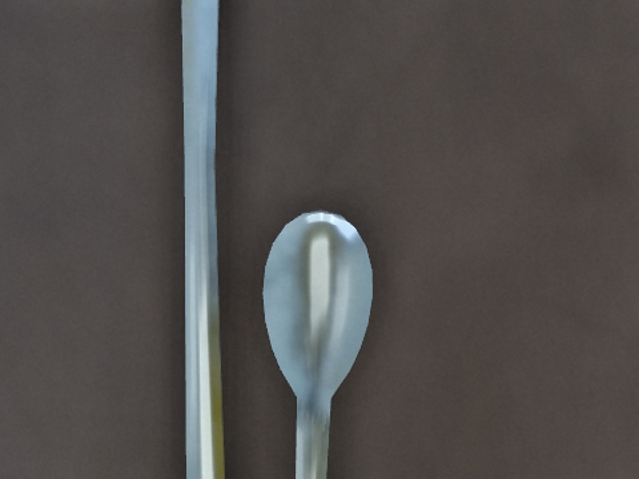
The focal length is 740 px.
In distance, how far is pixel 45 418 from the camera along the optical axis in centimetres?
10.0

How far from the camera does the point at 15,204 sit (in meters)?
0.10

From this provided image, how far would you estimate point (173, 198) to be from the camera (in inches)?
3.77

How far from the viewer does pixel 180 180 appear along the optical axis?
95 millimetres

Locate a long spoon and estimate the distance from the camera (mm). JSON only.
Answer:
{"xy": [313, 334], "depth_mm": 97}

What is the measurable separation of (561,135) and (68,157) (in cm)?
6.3

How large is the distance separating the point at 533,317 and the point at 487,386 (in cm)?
1.1

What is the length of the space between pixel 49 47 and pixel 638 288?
0.08m

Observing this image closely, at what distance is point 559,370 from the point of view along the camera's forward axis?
3.94 inches

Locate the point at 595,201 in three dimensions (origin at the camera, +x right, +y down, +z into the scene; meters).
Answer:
(0.036, -0.005, 0.096)

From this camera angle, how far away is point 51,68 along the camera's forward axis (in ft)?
0.30

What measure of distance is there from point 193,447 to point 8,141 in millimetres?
45

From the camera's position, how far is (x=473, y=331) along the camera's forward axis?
0.325 ft

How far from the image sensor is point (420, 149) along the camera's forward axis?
0.10 m

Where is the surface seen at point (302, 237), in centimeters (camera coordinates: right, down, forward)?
(-0.2, 0.0, 9.3)
